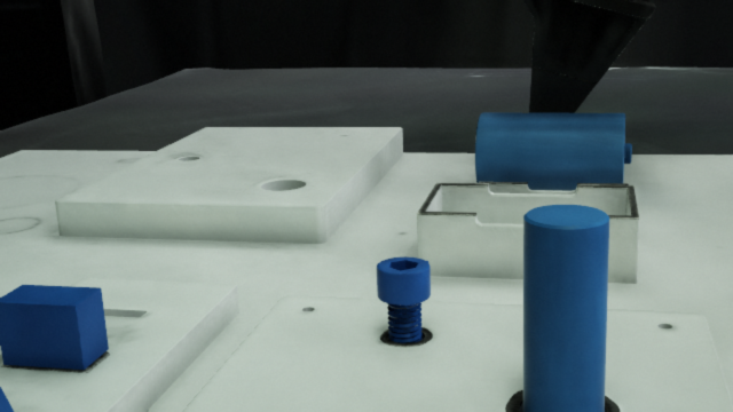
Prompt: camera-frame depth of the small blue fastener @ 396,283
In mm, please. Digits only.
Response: 217

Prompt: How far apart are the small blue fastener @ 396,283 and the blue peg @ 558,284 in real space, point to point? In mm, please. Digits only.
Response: 52

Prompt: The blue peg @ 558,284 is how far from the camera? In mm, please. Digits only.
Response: 174

